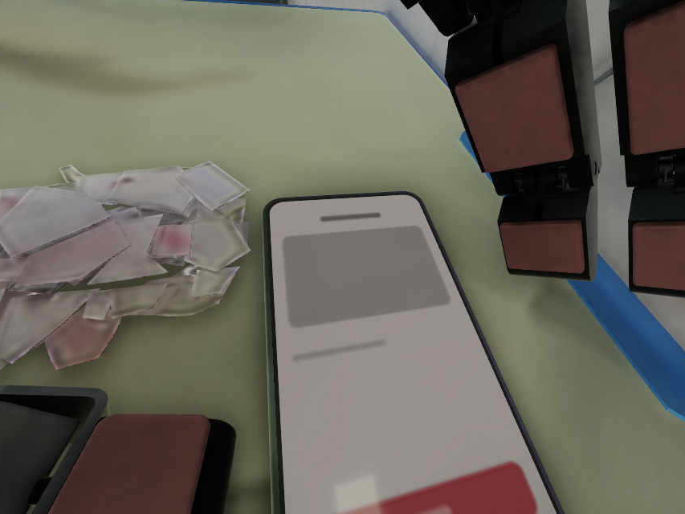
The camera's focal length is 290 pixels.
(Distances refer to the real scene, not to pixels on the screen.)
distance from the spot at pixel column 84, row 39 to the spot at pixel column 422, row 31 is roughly 26.6 cm
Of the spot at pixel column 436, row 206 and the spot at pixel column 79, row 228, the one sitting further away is the spot at pixel column 436, row 206.
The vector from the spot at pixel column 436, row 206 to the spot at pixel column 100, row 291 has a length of 14.7 cm.
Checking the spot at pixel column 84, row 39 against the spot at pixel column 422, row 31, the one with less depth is the spot at pixel column 84, row 39.
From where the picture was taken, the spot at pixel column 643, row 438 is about 9.4 cm away.
